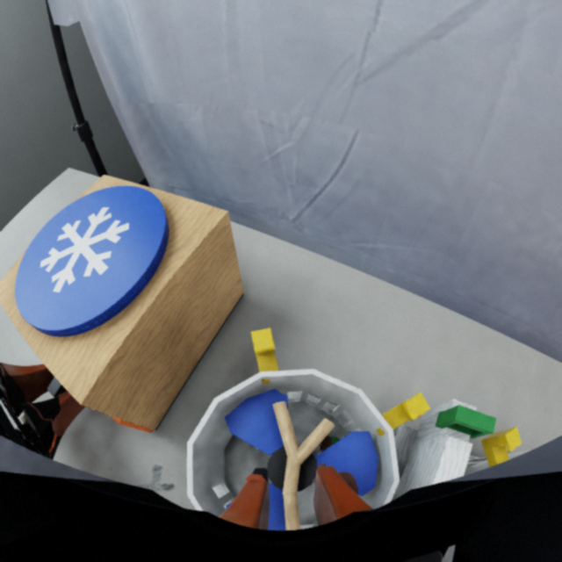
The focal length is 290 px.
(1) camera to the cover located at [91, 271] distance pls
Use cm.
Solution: About 17.5 cm.
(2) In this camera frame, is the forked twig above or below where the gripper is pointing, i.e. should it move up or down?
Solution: Shift down, then it points at the forked twig.
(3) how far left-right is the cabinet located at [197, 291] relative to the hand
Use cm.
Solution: Best guess: 7.2 cm to the left.
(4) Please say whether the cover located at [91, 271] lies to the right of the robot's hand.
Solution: no
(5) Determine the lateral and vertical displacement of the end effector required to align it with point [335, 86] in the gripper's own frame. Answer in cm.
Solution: It's 5.0 cm to the right and 28.9 cm up.
